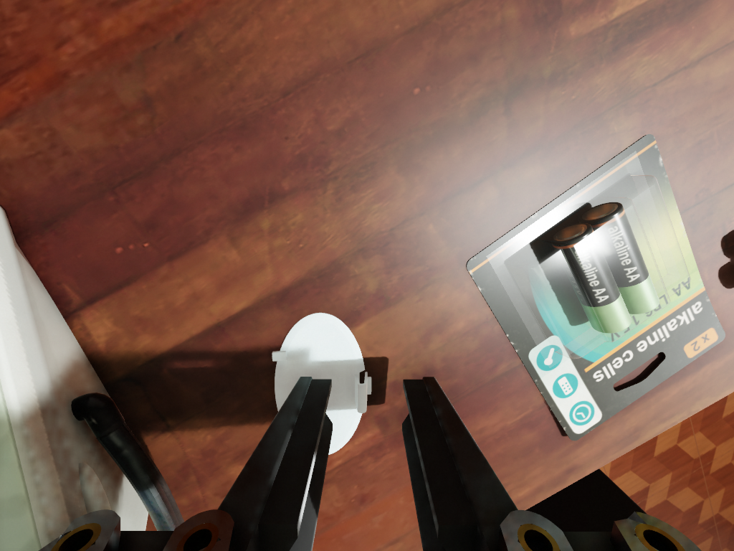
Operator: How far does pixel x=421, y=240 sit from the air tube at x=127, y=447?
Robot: 12.1 centimetres.
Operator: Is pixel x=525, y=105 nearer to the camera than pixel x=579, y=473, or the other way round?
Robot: Pixel x=525, y=105.
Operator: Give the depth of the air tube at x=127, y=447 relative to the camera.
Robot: 8.9 centimetres.
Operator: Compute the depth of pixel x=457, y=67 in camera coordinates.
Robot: 10.1 centimetres.
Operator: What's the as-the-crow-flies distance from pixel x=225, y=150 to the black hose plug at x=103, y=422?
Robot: 9.3 centimetres.
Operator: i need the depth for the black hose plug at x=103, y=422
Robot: 8.6 centimetres.
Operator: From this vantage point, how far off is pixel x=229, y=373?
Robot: 11.5 centimetres.
